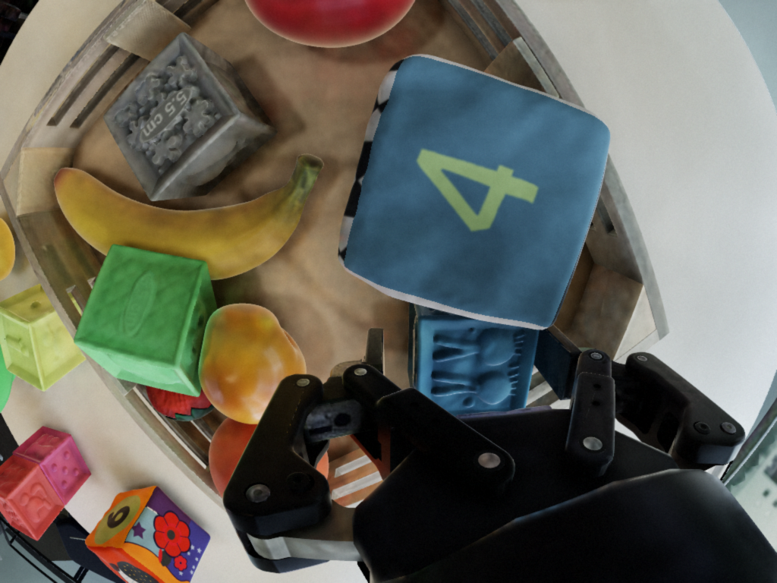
Along the gripper's pointing direction, how far is the fingertip plane from the spot at (94, 135) (millimetres)? 34mm
Using the camera on the wrist, should the hand be nudged up or down to point right at the spot at (94, 135)? up
Approach-axis distance from fingertips to the magenta block @ (51, 450), please. [millimetres] 7mm
Move the end effector until it points at the magenta block @ (51, 450) — how far in each direction, sideways and vertical (millimetres)? 353mm to the left, 137mm down
Would a move to the left bring the gripper in line with the spot at (259, 96)? (Y/N) Y
What lateral offset do the fingertips have to make up to be aligned with the spot at (654, 100) (millimetres)? 139mm to the right
What's the forward offset of the spot at (259, 96) from the fingertips along the tool axis (millimetres)? 33mm
How far above or below the gripper's pointing line is the spot at (259, 96) in the wrist camera image (millimetres)? 121mm up
